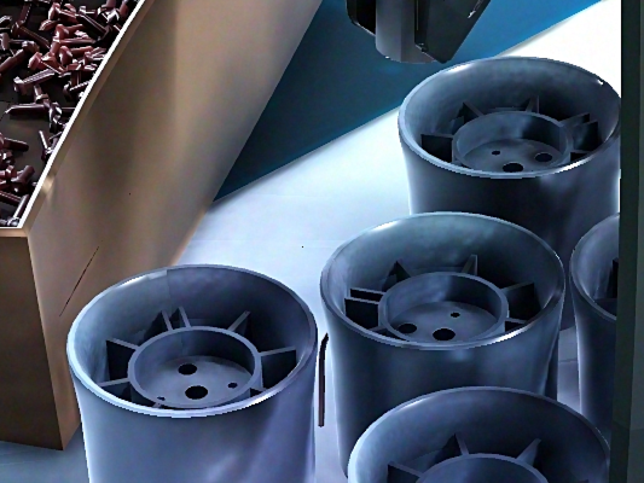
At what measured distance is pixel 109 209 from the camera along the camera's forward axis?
77.0 cm

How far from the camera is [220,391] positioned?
0.72 meters

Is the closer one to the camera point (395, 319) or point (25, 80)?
point (395, 319)

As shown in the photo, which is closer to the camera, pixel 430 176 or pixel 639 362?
pixel 639 362

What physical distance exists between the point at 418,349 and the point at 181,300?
0.209 ft

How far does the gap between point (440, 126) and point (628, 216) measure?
0.53 metres

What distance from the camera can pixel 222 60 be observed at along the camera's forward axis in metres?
0.84

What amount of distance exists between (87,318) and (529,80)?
14.9 cm

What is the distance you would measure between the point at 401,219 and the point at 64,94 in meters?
0.11

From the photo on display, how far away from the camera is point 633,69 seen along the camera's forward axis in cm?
26.3

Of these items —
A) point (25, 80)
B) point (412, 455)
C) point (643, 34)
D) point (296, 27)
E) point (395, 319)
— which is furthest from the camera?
point (296, 27)

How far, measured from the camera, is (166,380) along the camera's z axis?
2.362 feet

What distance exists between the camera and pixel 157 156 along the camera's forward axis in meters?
0.80

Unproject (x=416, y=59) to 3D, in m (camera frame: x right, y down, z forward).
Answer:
(0.021, -0.041, 0.700)

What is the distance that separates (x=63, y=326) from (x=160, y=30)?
9.2cm

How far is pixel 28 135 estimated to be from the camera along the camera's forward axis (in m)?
0.80

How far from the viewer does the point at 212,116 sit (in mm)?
838

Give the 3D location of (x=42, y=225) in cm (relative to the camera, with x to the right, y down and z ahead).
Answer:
(-6.5, -0.4, 72.4)

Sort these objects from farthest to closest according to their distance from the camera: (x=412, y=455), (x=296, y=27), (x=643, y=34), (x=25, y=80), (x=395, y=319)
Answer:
1. (x=296, y=27)
2. (x=25, y=80)
3. (x=395, y=319)
4. (x=412, y=455)
5. (x=643, y=34)

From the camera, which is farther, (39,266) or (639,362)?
(39,266)

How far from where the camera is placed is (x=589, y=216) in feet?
2.53

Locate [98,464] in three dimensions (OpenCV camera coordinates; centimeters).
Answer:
(-5.1, 5.1, 71.0)

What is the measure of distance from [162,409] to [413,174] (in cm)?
11.9
